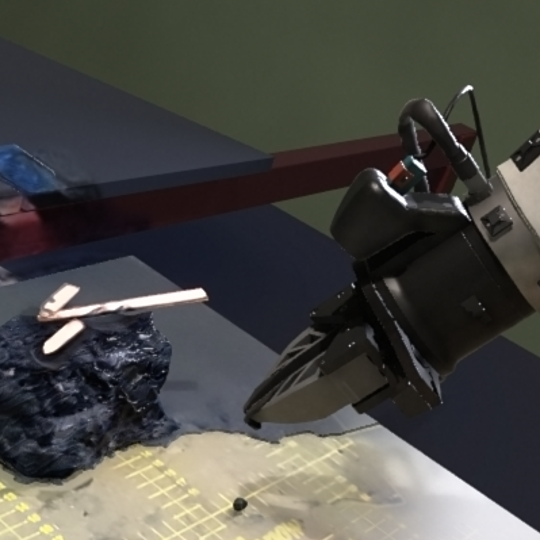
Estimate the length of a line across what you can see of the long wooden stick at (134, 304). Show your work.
Real size ≈ 10.9 cm
Edge pixels: (37, 318), (205, 294)
Size in pixels = sqrt((205 - 37)^2 + (318 - 294)^2) = 170 px
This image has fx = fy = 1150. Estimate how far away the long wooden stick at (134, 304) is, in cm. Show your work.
Distance from the camera = focal length * real size / size in pixels = 1150 * 10.9 / 170 = 73.7 cm
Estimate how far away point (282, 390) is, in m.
0.64
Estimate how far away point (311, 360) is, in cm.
63.4
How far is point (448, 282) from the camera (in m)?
0.59
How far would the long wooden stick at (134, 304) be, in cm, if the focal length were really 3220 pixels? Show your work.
Distance from the camera = focal length * real size / size in pixels = 3220 * 10.9 / 170 = 206.5 cm
